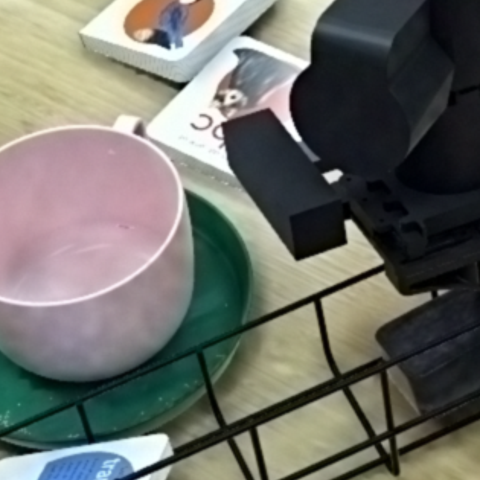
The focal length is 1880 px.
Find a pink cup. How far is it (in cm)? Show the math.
Position in the image: (66, 200)
Edge pixels: (34, 132), (115, 376)
Size in pixels = √((115 − 34)² + (376 − 132)²) = 257 px
Physical size ≈ 14.1 cm
Depth = focal length × physical size / size in pixels = 1880 × 14.1 / 257 = 103.1 cm
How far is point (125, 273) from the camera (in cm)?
105.2
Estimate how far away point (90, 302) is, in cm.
93.7
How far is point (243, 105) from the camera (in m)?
1.132
